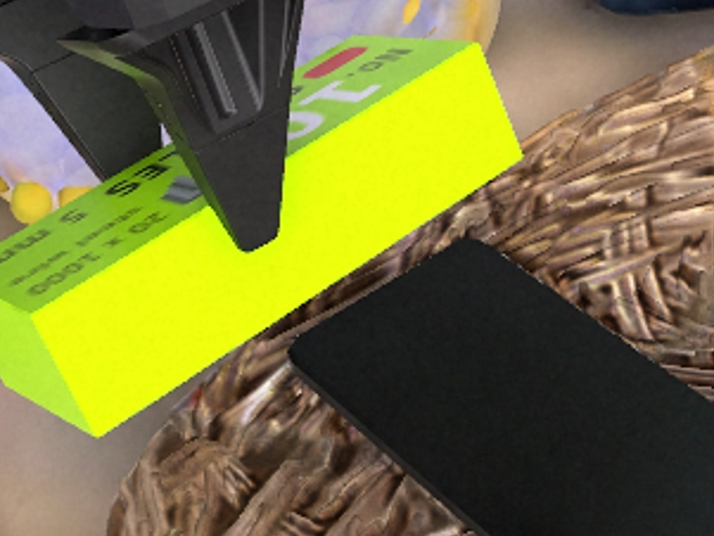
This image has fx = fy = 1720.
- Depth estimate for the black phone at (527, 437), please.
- 50.7 cm
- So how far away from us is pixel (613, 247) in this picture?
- 57.9 cm
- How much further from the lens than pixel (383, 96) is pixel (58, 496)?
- 13.6 cm
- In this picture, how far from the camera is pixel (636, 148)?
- 60.6 cm
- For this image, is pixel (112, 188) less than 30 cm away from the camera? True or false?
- false
